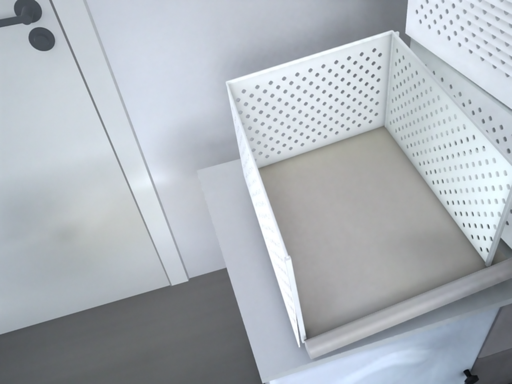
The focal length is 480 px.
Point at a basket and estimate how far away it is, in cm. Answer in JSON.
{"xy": [379, 271], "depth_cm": 74.4}
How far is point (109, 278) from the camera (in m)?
1.575
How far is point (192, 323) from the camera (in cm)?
156.6
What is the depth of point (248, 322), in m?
0.754
